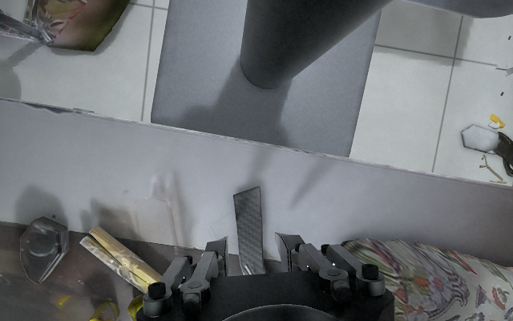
In the gripper's forward direction, the gap from the tips to the grey textured strip @ (x=248, y=220) measures 0.007 m.
The gap between the jaw tips and the point at (x=14, y=123) is about 0.183 m.
Compared with the fingertips, the grey textured strip @ (x=248, y=220) sits off to the side by 0.002 m left.
